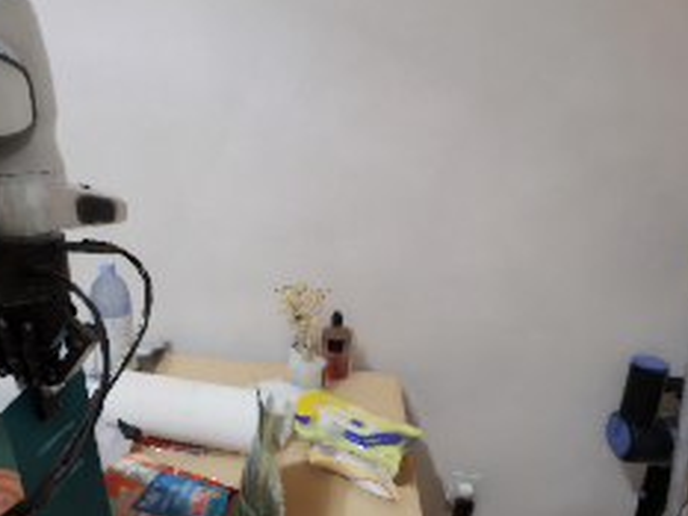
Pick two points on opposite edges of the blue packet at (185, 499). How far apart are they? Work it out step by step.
True size ≈ 12.0 cm
Endpoints: (145, 488), (224, 510)
Size in pixels = √((224 - 145)² + (510 - 488)²) = 82 px
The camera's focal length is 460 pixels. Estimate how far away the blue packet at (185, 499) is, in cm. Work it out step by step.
Distance = focal length × true size / size in pixels = 460 × 12.0 / 82 = 67.3 cm
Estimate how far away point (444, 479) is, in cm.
113.6
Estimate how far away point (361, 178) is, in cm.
94.8
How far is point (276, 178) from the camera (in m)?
0.973
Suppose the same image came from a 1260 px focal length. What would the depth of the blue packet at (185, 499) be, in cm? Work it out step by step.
Distance = focal length × true size / size in pixels = 1260 × 12.0 / 82 = 184.4 cm
